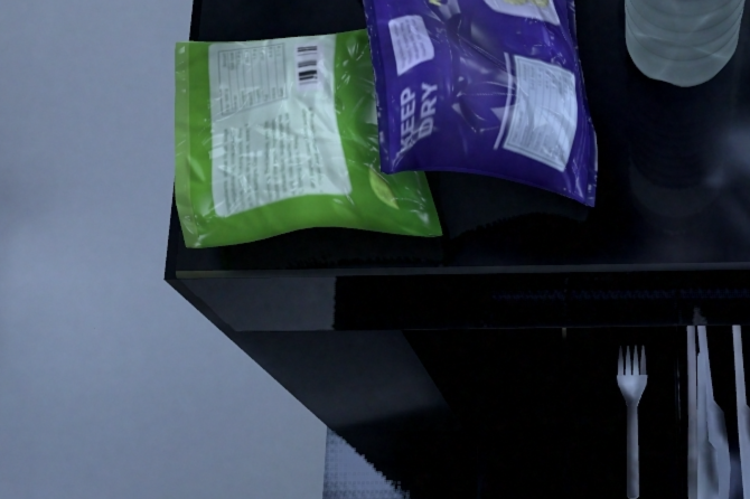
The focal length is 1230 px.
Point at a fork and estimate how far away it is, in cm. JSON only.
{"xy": [634, 393], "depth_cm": 103.0}
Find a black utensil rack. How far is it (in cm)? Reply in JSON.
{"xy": [571, 440], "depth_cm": 102.5}
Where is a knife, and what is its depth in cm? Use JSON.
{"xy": [693, 472], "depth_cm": 100.7}
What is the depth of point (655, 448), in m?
1.018
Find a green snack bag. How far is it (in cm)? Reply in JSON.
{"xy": [247, 100], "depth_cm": 62.1}
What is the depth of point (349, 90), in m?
0.613
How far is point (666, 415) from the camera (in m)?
1.025
